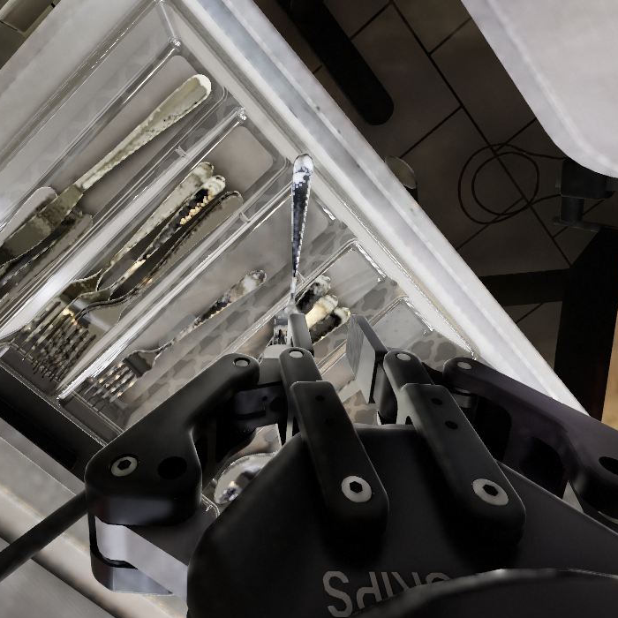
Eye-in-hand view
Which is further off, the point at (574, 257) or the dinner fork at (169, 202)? The point at (574, 257) is the farther one.
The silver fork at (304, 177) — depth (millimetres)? Its depth is about 226 mm.
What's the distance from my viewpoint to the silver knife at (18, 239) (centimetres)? The camera is 24.4 cm from the silver knife at (18, 239).
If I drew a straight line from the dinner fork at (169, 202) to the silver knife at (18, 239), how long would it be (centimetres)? I'd say 11.5 cm.
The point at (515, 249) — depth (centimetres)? It's about 107.3 cm away.
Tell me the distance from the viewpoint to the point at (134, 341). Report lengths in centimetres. Roughly 29.6 cm.
